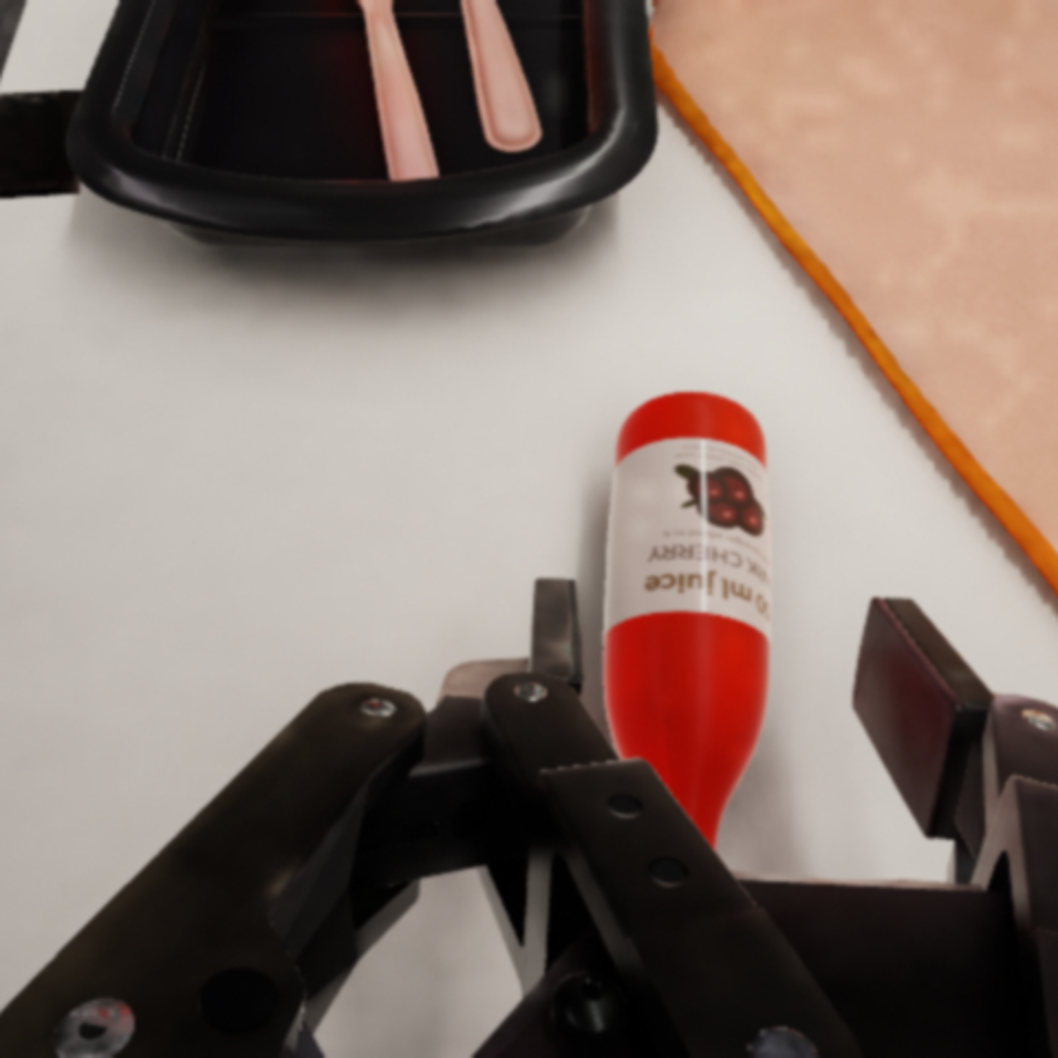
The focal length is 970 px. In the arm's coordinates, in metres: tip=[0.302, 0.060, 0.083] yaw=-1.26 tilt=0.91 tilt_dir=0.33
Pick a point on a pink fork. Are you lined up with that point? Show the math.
Pink fork: at (408, 155)
Going straight down, the gripper lands at: (711, 641)
Error right in the image: about -0.077 m
Error up in the image: about 0.157 m
Image right, in the arm's axes = (cos(yaw), sin(yaw)) = (cos(-1.26), sin(-1.26)) = (0.306, -0.952)
Image up, in the arm's axes = (-sin(yaw), cos(yaw)) = (0.952, 0.306)
Move = error right * image right + error up * image up = -0.077 * (0.306, -0.952) + 0.157 * (0.952, 0.306) = (0.126, 0.121) m
Goal = tip + move = (0.302, 0.060) + (0.126, 0.121) = (0.428, 0.181) m
Length of the move = sqrt(0.126^2 + 0.121^2) = 0.175 m
Lined up (within 0.02 m)? 0.175 >= 0.02, so no
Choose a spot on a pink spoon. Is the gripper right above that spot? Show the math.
Pink spoon: at (501, 80)
Going straight down, the gripper lands at: (711, 641)
Error right in the image: about -0.053 m
Error up in the image: about 0.195 m
Image right, in the arm's axes = (cos(yaw), sin(yaw)) = (cos(-1.26), sin(-1.26)) = (0.306, -0.952)
Image up, in the arm's axes = (-sin(yaw), cos(yaw)) = (0.952, 0.306)
Move = error right * image right + error up * image up = -0.053 * (0.306, -0.952) + 0.195 * (0.952, 0.306) = (0.169, 0.110) m
Goal = tip + move = (0.302, 0.060) + (0.169, 0.110) = (0.471, 0.170) m
Length of the move = sqrt(0.169^2 + 0.110^2) = 0.202 m
Lined up (within 0.02 m)? 0.202 >= 0.02, so no
